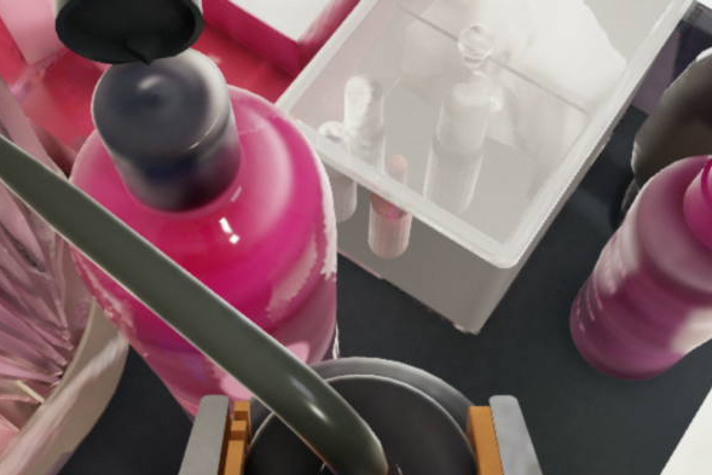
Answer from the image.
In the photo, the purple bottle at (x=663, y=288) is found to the right of the gripper.
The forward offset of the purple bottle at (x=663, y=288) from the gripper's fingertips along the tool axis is 15.1 cm.
